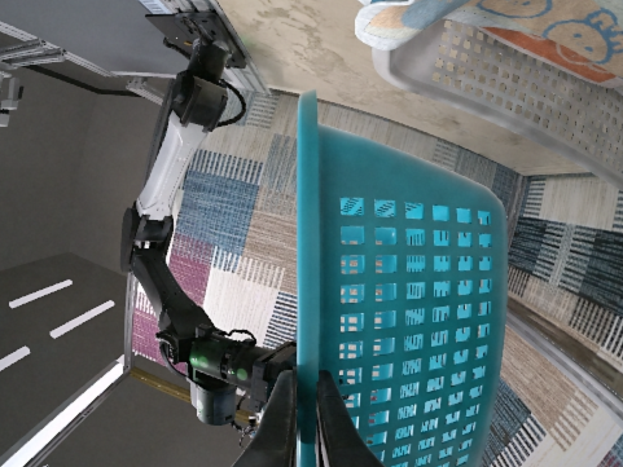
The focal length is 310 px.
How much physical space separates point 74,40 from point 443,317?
83.6 cm

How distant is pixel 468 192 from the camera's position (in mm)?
126

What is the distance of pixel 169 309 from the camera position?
409 millimetres

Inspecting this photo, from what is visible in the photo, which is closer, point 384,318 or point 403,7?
point 403,7

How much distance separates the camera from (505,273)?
0.130 m

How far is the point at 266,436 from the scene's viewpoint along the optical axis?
60 mm

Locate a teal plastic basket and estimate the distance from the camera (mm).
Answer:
(450,197), 122 mm

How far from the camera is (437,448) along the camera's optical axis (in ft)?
0.362

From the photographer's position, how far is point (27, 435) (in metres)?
0.359

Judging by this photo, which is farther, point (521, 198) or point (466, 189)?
point (521, 198)

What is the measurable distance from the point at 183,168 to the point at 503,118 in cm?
46.7

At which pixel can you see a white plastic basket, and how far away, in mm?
(412, 69), 233 mm

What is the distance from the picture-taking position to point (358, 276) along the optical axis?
0.107 meters

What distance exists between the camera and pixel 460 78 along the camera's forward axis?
8.91 inches

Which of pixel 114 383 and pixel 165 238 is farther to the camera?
pixel 114 383

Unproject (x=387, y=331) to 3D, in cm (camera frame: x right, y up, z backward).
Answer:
(2.9, -3.7, -10.8)

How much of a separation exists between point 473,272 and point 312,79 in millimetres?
550

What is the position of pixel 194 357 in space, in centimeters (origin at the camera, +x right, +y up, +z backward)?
(-14.9, -15.8, -34.8)

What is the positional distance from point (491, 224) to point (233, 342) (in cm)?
33.4
